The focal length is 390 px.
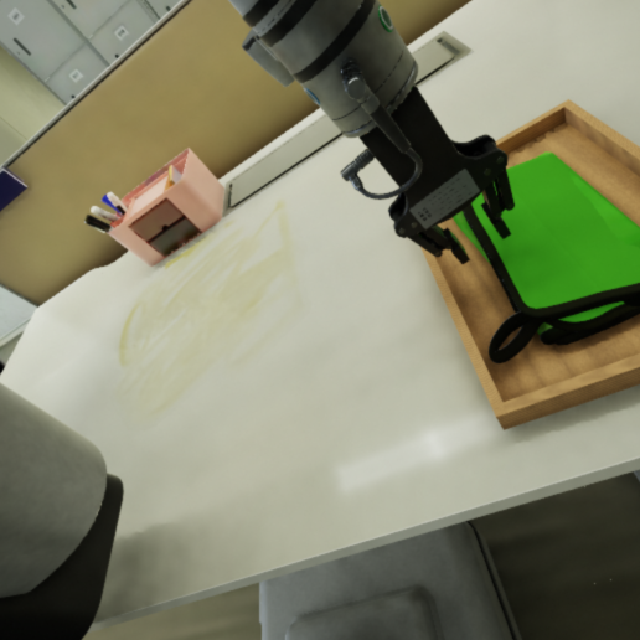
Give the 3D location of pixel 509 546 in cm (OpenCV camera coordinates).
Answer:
(45.6, 54.5, 90.6)

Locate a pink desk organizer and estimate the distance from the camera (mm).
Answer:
[165,225], 754 mm

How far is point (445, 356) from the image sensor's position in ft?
1.09

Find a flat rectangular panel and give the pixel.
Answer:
(230, 210)

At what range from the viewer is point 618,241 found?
0.29m

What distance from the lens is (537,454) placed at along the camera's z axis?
253mm

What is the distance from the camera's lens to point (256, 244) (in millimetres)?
632

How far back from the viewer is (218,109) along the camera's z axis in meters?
0.83

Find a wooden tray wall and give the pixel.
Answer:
(605, 139)

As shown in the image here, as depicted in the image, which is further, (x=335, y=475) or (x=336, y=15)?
(x=335, y=475)

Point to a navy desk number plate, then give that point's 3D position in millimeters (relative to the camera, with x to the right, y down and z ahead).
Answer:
(11, 184), at (-663, -291, 877)

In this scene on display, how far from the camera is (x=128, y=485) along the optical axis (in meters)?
0.46

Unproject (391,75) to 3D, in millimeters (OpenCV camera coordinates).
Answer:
(39, -131, 213)

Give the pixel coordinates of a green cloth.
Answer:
(592,288)

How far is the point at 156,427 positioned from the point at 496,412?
1.351ft

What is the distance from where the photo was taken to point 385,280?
1.399 ft

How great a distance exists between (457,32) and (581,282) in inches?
23.96

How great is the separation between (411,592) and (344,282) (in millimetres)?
594

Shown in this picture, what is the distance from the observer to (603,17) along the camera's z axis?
1.580 ft

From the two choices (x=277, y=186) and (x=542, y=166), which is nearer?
(x=542, y=166)

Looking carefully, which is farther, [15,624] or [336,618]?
[336,618]

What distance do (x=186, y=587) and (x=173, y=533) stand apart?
5.7cm
